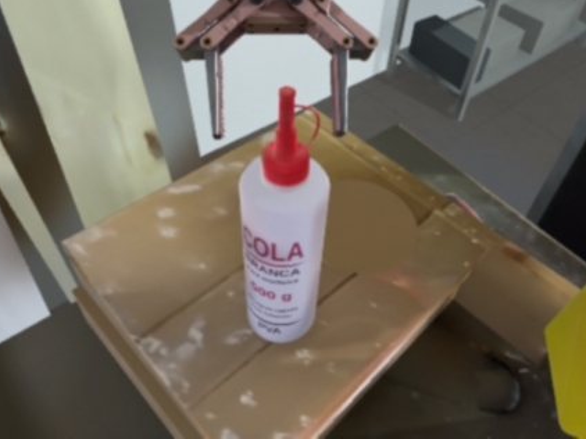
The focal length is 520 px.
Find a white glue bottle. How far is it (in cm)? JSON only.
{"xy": [268, 221], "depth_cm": 33.3}
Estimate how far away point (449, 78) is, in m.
2.175
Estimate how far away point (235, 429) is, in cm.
39.7
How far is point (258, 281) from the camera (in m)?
0.388
